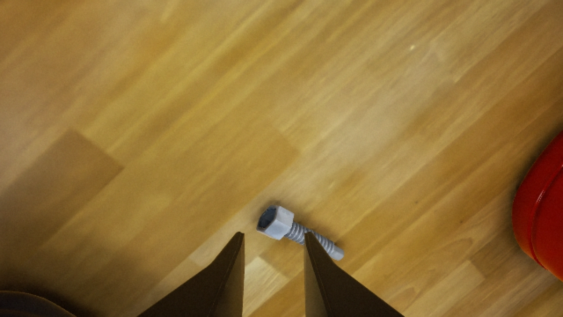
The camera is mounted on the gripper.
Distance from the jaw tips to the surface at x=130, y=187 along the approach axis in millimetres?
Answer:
Approx. 43 millimetres.
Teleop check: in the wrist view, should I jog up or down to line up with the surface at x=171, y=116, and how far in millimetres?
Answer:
42 millimetres up.
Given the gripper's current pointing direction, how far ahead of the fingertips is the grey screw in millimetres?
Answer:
Approx. 63 millimetres.
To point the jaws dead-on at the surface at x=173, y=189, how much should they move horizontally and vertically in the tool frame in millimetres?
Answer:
46 millimetres to the left, 9 millimetres up.
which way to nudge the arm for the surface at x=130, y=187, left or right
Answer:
Left.
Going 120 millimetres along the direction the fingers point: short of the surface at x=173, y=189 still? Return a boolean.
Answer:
False
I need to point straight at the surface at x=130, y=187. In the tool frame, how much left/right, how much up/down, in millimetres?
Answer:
63 millimetres to the left, 11 millimetres up.
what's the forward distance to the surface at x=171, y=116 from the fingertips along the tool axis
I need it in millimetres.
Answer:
Approx. 40 millimetres.
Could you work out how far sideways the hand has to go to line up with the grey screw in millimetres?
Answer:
4 millimetres to the left.
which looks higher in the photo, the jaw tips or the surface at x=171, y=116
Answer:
The surface at x=171, y=116.
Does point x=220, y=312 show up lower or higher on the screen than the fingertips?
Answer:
Lower.
